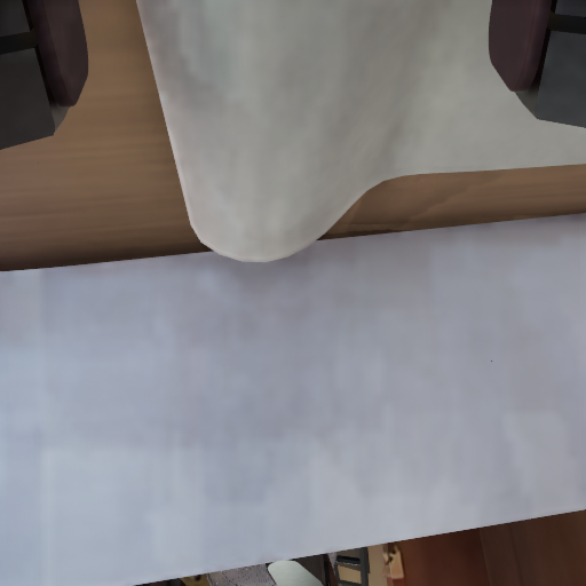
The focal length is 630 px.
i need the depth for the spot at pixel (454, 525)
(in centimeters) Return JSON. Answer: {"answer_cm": 28.2}
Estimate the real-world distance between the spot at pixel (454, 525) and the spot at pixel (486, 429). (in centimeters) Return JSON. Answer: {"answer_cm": 4.7}
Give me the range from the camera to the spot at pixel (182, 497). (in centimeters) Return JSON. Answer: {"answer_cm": 27.7}
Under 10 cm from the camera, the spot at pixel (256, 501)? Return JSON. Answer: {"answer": false}
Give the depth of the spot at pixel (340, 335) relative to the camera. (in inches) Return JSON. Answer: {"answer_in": 12.2}
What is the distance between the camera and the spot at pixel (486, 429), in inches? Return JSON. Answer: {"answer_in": 11.8}
